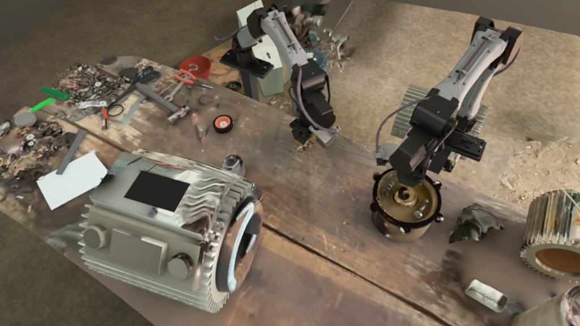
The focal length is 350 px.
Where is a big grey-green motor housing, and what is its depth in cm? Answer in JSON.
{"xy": [147, 236], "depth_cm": 67.0}
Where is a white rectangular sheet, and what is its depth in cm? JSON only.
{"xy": [81, 174], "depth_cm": 111.9}
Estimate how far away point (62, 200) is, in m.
1.059
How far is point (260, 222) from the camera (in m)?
0.868
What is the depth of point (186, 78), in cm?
137.3
